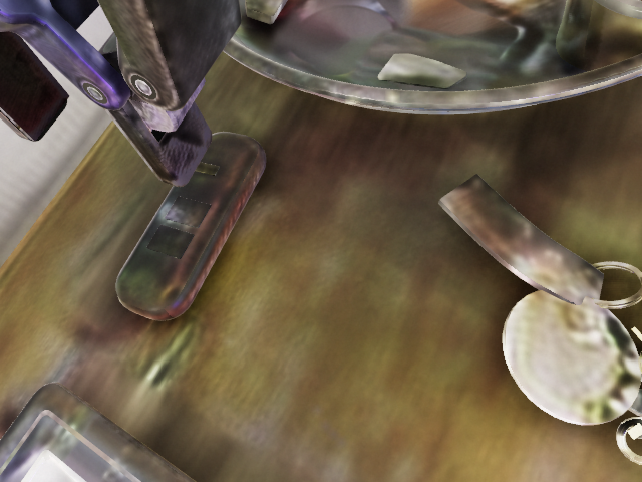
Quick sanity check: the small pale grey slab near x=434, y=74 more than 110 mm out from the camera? yes
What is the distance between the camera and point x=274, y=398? Its depth is about 186 mm.
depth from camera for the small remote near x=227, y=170 227 mm, roughly.
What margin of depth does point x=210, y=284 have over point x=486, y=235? By about 45 mm.
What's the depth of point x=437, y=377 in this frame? Depth: 176 mm.
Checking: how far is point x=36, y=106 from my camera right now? Close to 169 mm.
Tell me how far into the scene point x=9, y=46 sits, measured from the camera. It's roughly 155 mm from the lens.
